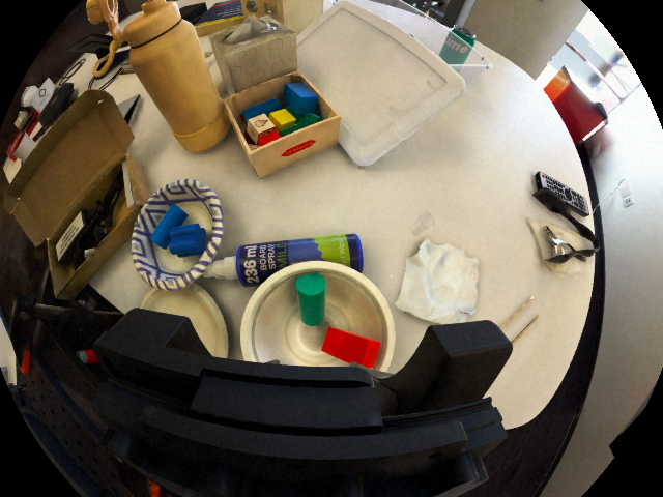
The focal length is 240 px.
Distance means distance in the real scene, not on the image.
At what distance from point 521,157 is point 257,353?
58.5 centimetres

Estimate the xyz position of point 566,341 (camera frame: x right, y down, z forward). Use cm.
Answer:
(45.3, 17.9, 28.6)

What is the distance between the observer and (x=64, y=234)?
0.823ft

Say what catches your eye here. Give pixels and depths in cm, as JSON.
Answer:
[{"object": "water bottle", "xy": [155, 60], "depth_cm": 15.7}, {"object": "cardboard box", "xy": [82, 132], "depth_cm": 21.6}, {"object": "paper towel", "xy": [436, 275], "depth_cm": 30.1}, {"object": "green block", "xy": [311, 305], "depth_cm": 23.3}]

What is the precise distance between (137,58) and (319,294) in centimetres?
33.4

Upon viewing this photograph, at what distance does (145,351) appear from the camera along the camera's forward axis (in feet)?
0.11

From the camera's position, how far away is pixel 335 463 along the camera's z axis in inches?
0.89

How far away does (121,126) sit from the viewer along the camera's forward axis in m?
0.25

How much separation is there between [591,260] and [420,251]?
49.7 cm

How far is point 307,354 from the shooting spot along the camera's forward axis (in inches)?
10.50

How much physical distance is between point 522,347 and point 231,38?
65.0 centimetres

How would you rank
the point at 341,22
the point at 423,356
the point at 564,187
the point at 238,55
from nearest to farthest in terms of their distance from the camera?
the point at 423,356 < the point at 238,55 < the point at 341,22 < the point at 564,187

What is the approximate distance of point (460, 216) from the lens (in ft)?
1.08

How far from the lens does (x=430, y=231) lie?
0.32 meters

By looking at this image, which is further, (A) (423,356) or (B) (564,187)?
(B) (564,187)

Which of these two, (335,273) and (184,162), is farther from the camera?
(184,162)

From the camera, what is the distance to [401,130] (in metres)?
0.29

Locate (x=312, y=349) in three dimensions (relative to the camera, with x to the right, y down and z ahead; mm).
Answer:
(-23, 119, 268)
